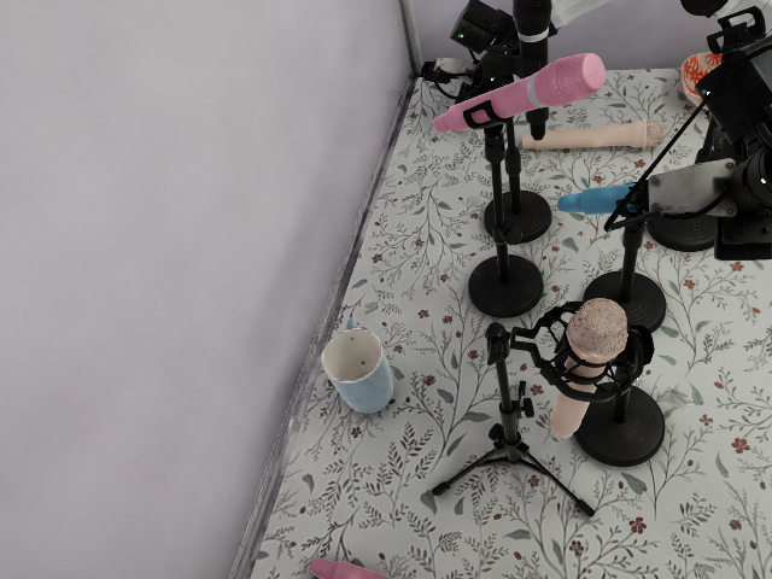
The true length of the light blue mug at pixel (352, 351), not its pixel size, is 0.121 meters.
Between the black stand at pixel (512, 292) and the black tripod stand at pixel (507, 436), the one closer to the camera is the black tripod stand.
The range from the camera to the pink microphone at pixel (526, 95) is 0.663 meters.
The estimated width of the light blue mug at pixel (352, 351) is 0.084 meters.
The image puts the blue microphone at pixel (596, 202) at a depth of 0.769 meters.
